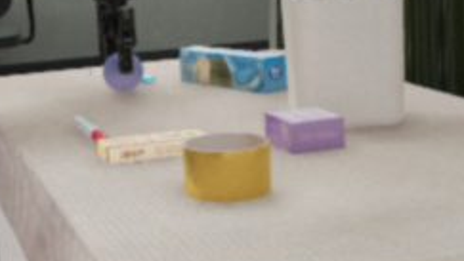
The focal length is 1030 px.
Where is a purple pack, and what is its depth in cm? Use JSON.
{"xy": [304, 128], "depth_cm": 115.0}
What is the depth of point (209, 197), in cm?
98.4
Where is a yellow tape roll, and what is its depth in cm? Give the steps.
Position in the image: (232, 159)
Edges: (183, 167), (271, 167)
Size in pixels = 271 - 183 = 88 px
True size ≈ 8.4 cm
Depth = focal length × true size / size in pixels = 1030 × 8.4 / 88 = 98.3 cm
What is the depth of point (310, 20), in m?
1.242
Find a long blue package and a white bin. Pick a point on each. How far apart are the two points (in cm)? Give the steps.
Long blue package: pixel (195, 60), depth ≈ 165.0 cm
White bin: pixel (367, 31), depth ≈ 123.9 cm
Gap in the image plane ≈ 17.4 cm
Depth gap = 165.0 - 123.9 = 41.1 cm
Straight-line distance = √(gap in the image plane² + depth gap²) = √(17.4² + 41.1²) = 44.6 cm
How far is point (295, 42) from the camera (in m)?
1.261
